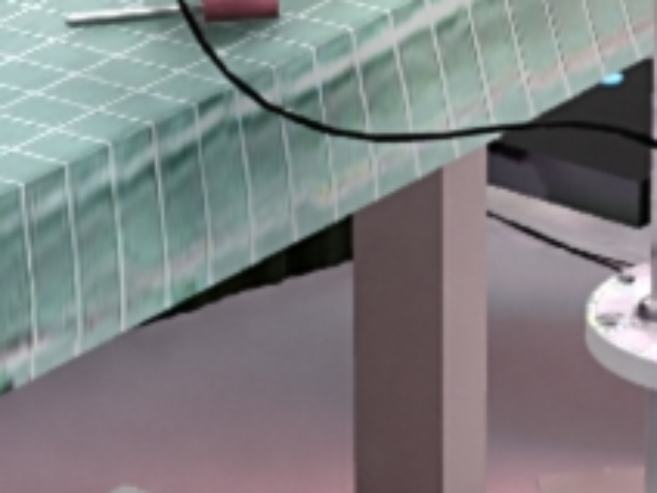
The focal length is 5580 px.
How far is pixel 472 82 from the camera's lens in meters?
3.47

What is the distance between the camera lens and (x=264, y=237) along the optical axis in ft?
10.86

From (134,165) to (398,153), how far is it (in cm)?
24.3

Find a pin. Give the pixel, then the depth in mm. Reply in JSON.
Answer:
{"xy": [243, 4], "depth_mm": 3380}

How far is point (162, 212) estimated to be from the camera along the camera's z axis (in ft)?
10.63

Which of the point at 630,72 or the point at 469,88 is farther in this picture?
the point at 630,72

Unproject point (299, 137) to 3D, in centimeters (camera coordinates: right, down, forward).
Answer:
(-1.8, -6.5, 334.0)

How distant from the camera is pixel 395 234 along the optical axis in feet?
13.46

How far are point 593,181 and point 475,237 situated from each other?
35.43 inches

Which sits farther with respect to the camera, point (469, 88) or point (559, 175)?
point (559, 175)

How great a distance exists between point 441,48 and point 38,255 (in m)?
0.40

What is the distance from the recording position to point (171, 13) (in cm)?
338.5

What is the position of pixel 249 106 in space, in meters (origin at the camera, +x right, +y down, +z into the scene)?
(-0.047, -0.083, 3.306)

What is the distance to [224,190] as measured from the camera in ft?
10.78

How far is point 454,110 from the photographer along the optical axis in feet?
11.34

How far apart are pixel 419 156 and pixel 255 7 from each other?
5.61 inches

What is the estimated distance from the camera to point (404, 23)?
11.232 feet
